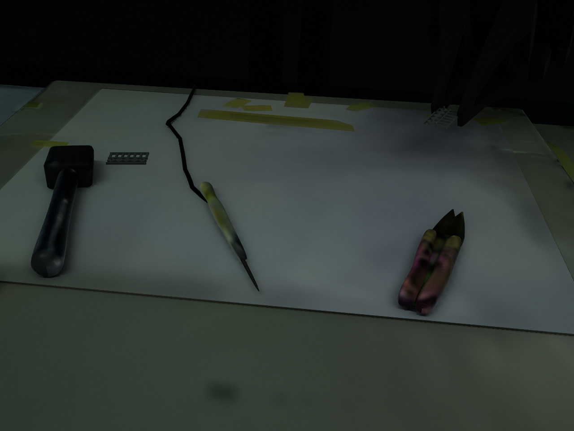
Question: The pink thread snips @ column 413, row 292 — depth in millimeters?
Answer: It's about 277 mm away.

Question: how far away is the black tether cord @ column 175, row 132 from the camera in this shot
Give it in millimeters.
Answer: About 436 mm.

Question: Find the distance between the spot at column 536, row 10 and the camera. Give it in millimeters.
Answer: Maybe 362 mm.

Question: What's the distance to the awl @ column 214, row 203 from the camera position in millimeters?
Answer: The camera is 344 mm from the awl @ column 214, row 203.

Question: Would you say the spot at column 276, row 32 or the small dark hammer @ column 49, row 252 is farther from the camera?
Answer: The spot at column 276, row 32 is further away.

